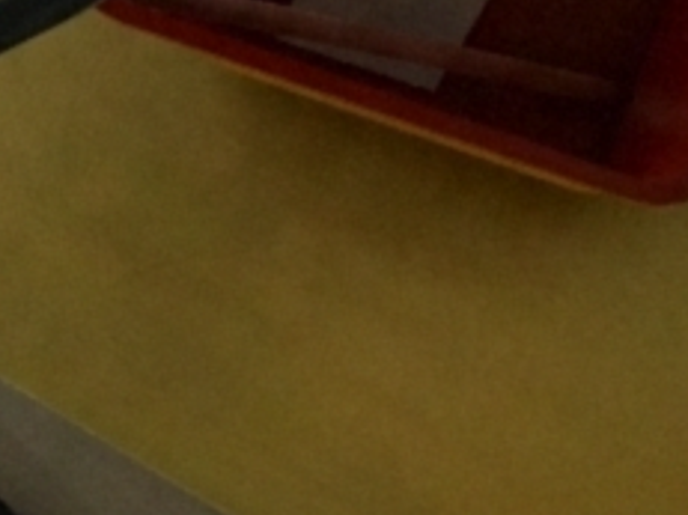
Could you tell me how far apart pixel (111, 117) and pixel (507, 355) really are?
~11.9cm

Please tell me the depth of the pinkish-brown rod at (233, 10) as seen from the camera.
Estimated at 26.7cm.

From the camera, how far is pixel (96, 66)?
That's 34.6cm.

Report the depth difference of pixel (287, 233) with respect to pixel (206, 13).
7.5cm behind.

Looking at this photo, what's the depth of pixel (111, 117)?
About 34.5cm.

